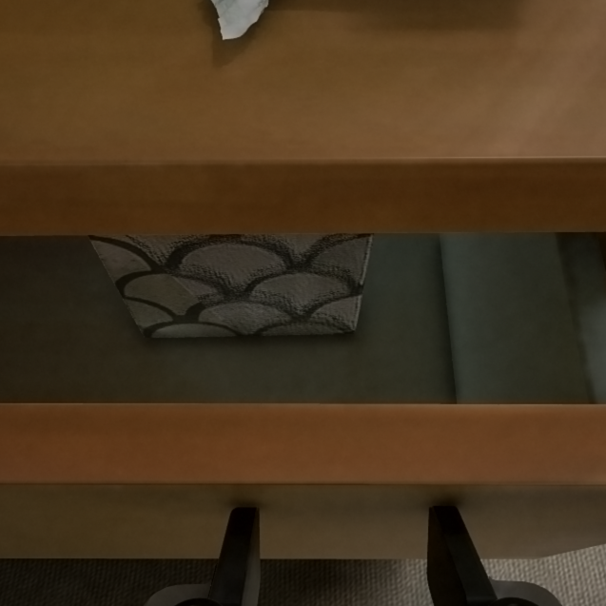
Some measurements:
As seen in the photo, which lies farther from the camera: point 107,512 or point 564,208?
point 107,512
Please tell me the depth of point 213,409 as seen from the camera. Answer in mm.
131 millimeters
ok so point 387,454 and point 455,90, which one is further away from the camera in this shot
point 387,454
Estimate how far point 564,208 lies from point 387,454 in the physical scene. Answer in mm.
58 millimeters
For this image, determine the depth of point 457,585. Answer in mm.
122 millimeters
What's the depth of point 442,518 in this frame (mm)?
142 millimeters
